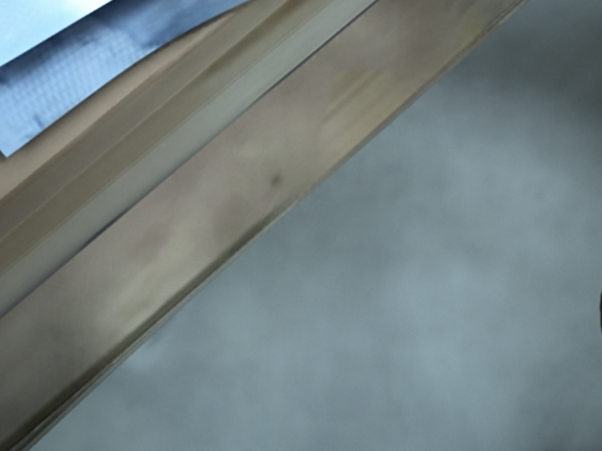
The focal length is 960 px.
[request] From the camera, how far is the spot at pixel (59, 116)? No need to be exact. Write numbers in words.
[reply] Seventeen centimetres.
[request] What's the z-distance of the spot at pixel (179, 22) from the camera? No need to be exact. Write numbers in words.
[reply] Seventeen centimetres.
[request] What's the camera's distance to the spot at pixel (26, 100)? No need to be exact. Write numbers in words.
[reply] Seventeen centimetres.
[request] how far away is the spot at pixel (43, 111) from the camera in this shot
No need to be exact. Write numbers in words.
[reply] Seventeen centimetres.
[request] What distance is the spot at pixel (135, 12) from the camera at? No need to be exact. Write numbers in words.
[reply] Seventeen centimetres.
